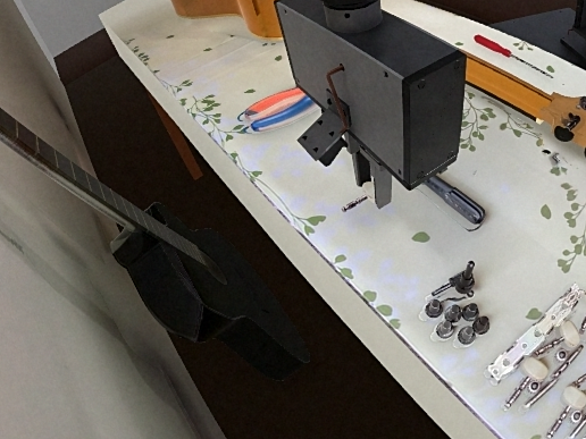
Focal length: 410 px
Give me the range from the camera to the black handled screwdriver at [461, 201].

35.4 cm

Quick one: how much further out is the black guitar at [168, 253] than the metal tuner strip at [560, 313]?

33.0 cm

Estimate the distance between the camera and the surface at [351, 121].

27.6 cm

